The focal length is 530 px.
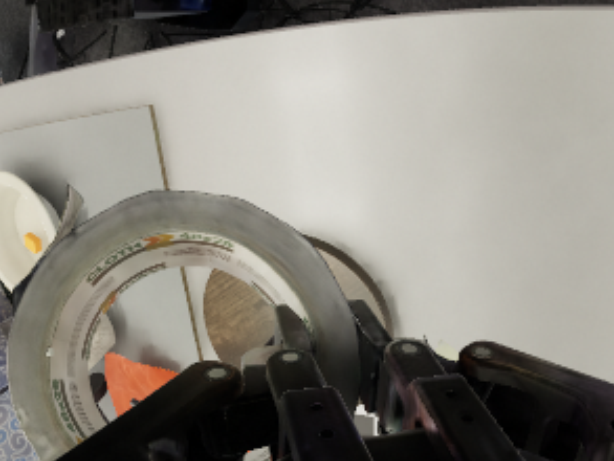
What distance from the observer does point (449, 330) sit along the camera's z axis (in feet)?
1.272

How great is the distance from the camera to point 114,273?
16.1cm

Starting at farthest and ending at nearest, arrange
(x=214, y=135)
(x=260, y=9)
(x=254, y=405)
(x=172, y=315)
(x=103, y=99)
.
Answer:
1. (x=260, y=9)
2. (x=172, y=315)
3. (x=103, y=99)
4. (x=214, y=135)
5. (x=254, y=405)

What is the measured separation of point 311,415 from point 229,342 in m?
0.377

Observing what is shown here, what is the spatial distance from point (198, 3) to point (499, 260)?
0.845 meters

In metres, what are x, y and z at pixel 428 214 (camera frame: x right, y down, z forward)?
(0.086, -0.011, 0.365)

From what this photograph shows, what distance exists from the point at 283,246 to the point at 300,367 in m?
0.043

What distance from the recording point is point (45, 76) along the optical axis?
1.518 feet

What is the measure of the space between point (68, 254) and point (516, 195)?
0.288 m

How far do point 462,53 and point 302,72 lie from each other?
0.374ft

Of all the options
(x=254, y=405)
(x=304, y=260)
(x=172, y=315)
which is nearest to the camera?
(x=254, y=405)

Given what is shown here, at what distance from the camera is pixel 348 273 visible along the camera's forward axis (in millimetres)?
388

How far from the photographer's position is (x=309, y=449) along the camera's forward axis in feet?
0.275

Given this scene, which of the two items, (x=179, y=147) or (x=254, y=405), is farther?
(x=179, y=147)

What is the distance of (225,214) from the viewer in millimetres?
152

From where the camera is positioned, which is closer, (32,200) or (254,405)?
(254,405)

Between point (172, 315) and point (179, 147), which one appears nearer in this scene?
point (179, 147)

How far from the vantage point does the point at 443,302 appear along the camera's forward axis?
15.07 inches

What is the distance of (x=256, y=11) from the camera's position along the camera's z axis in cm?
110.2

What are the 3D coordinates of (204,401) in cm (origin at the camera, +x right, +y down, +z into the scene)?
(-2.1, 3.7, 10.7)

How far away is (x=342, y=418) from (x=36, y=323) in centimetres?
9.3

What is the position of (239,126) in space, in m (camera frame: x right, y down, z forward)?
(-0.051, -0.080, 0.400)

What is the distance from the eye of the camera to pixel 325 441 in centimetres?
8.6
